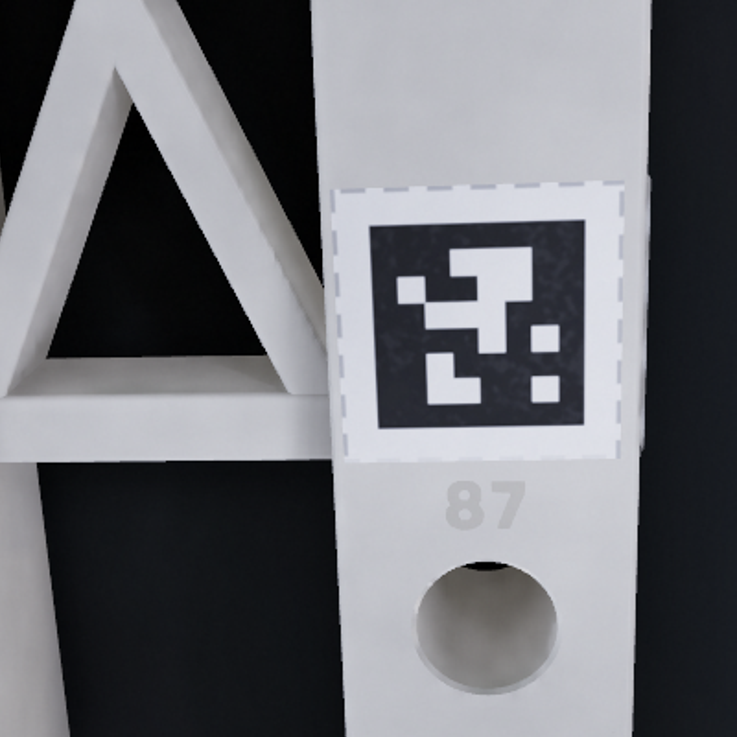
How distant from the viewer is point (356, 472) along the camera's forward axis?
0.135 m

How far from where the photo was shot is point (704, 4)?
0.149 metres

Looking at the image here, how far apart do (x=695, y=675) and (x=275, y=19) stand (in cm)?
9.5

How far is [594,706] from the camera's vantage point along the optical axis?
140 mm

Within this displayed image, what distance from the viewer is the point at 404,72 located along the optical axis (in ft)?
0.406

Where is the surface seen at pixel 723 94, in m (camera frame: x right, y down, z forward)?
(0.039, -0.030, 0.152)

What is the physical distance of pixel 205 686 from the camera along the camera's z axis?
177 mm

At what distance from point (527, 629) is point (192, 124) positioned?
65 millimetres

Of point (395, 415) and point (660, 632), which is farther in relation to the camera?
point (660, 632)

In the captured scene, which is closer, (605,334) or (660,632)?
(605,334)

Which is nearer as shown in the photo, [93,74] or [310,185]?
[93,74]

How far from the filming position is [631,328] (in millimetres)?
128

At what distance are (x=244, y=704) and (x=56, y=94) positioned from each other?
0.275 ft

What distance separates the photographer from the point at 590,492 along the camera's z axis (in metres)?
0.133

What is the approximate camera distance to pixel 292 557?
17.1 centimetres

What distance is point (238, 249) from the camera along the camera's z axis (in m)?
0.137

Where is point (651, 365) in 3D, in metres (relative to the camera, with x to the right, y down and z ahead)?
(0.033, 0.000, 0.161)

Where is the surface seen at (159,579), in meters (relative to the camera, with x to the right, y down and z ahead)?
(-0.027, 0.027, 0.174)

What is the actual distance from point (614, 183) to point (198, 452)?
51 millimetres
